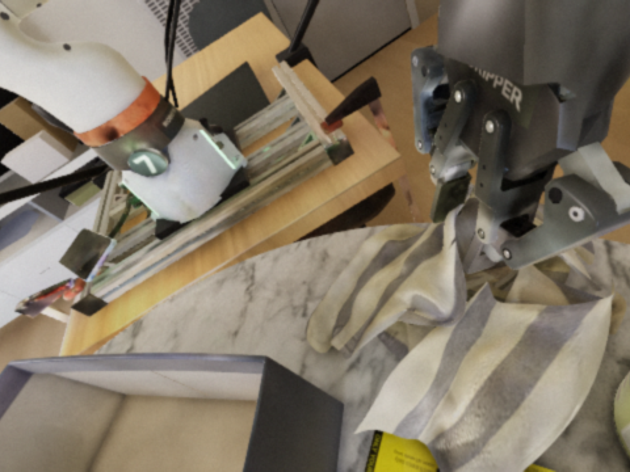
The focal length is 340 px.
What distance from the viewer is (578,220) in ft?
0.34

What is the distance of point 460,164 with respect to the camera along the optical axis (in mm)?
191

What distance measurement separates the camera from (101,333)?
552 millimetres

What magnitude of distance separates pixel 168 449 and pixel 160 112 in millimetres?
398

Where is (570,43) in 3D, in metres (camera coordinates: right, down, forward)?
(0.072, -0.054, 0.086)

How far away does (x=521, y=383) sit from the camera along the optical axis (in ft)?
0.60

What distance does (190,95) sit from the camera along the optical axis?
1061mm

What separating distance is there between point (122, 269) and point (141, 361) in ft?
1.19

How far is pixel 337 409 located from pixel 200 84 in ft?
3.55

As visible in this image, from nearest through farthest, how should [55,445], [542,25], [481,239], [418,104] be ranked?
[542,25] < [481,239] < [418,104] < [55,445]

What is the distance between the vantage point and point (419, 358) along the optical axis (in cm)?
21.7

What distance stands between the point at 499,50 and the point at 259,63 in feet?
3.25

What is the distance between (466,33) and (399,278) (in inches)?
6.84

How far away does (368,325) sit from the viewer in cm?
24.4

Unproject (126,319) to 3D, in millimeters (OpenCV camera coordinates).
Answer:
(-280, 127, 544)

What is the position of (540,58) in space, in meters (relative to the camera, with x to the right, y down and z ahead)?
(0.067, -0.052, 0.092)

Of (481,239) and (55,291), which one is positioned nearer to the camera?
(481,239)

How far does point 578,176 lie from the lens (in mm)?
106

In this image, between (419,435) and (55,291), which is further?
(55,291)

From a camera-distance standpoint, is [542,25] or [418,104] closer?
[542,25]

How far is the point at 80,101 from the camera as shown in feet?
1.38

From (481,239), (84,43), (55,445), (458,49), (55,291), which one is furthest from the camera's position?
(55,291)

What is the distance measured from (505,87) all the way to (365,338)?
0.18 m
